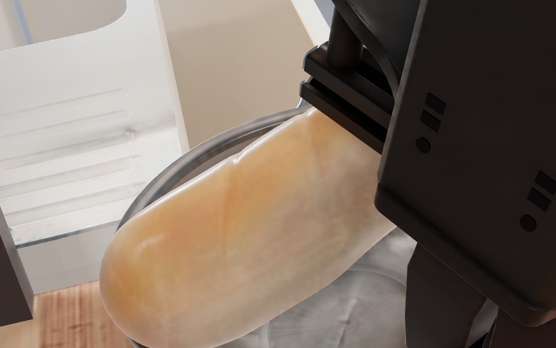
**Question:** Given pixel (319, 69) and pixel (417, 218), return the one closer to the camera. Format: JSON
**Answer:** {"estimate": "pixel (417, 218)"}

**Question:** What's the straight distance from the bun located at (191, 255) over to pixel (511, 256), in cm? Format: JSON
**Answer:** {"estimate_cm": 7.2}

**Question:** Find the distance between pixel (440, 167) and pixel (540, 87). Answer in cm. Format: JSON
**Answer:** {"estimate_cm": 2.0}

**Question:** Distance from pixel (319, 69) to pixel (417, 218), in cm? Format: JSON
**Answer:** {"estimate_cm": 5.3}

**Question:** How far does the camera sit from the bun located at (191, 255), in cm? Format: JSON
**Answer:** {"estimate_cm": 16.6}

